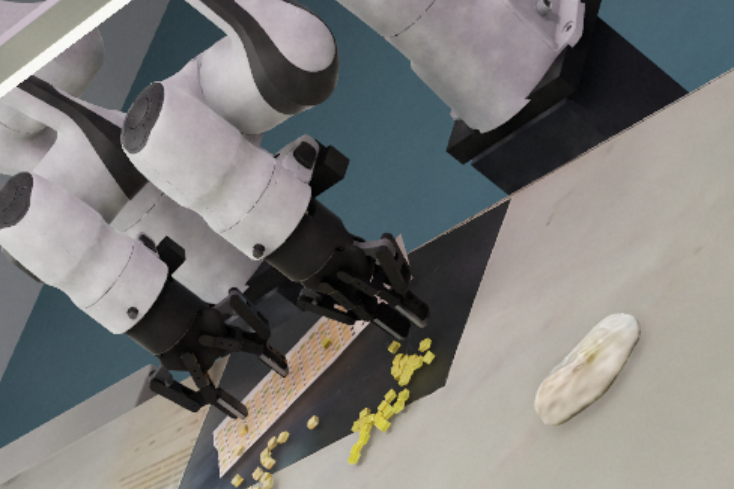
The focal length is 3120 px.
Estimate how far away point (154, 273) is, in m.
3.12
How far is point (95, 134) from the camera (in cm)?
314.3
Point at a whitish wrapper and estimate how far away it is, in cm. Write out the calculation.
Pixel: (594, 363)
Edge pixels: (541, 418), (639, 320)
Size in the image = sqrt((639 - 541)**2 + (418 - 320)**2) = 139 px
Physical size ~ 11.8 cm
Distance = focal length * physical size / size in the image = 3120 * 11.8 / 139 = 264.9 cm
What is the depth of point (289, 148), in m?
2.95
